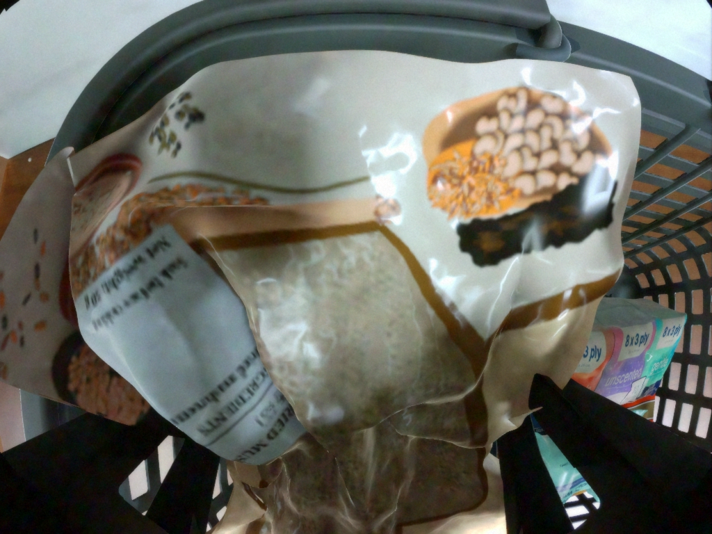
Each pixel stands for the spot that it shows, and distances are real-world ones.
A straight line from the spot at pixel (234, 477) to the spot at pixel (55, 414) would be 74 millimeters long.
Looking at the spot at pixel (74, 99) and the spot at pixel (243, 477), the one further back is the spot at pixel (74, 99).
Judging by eye, the spot at pixel (137, 211) is 38 millimeters from the camera.
Looking at the spot at pixel (694, 195) and the spot at pixel (234, 477), what sits nearer the lens is the spot at pixel (234, 477).
The spot at pixel (55, 414) is at a depth of 82 millimeters.
In the real scene, the spot at pixel (74, 99) and the spot at pixel (640, 299) are separated by 713 millimeters, point to point.
A string stretched from the spot at pixel (694, 195) to the spot at pixel (137, 211) would measure 262 millimeters.
